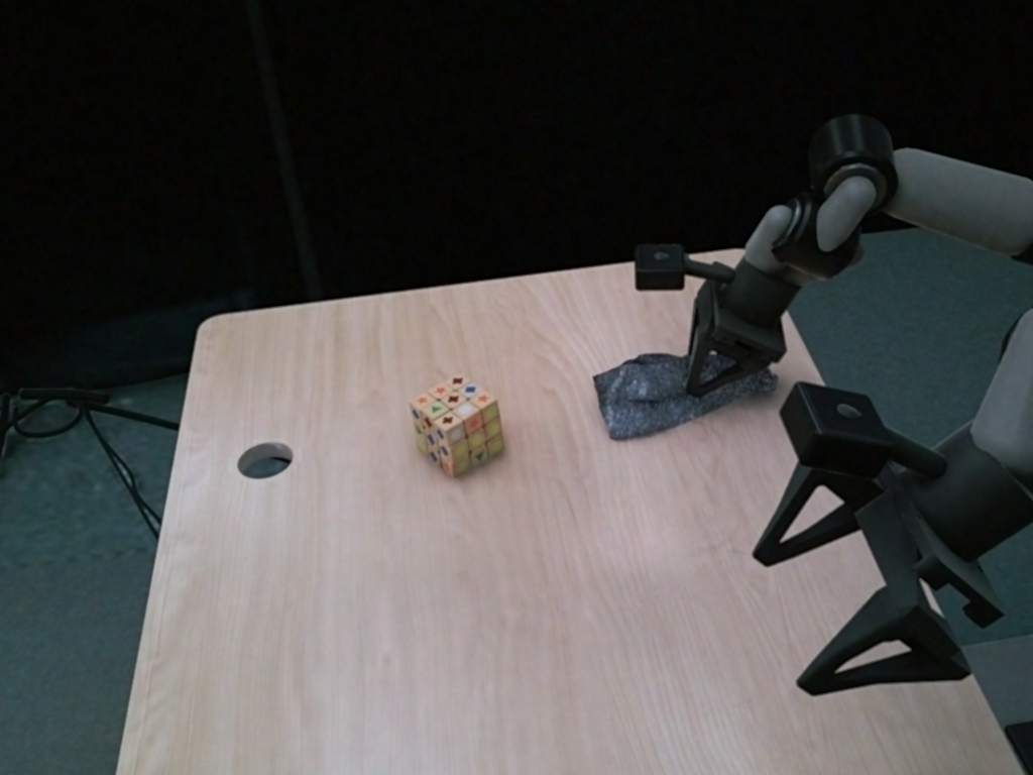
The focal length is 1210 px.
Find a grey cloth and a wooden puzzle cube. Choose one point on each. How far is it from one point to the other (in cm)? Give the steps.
Grey cloth: pixel (658, 388), depth ≈ 107.3 cm
Wooden puzzle cube: pixel (444, 421), depth ≈ 102.3 cm
Gap across the image ≈ 18.9 cm
Depth gap = 107.3 - 102.3 = 5.0 cm
Total distance = sqrt(gap across the image^2 + depth gap^2) = sqrt(18.9^2 + 5.0^2) = 19.6 cm
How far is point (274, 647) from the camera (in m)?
0.916
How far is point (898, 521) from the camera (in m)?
0.588
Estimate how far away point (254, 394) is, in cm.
117.2
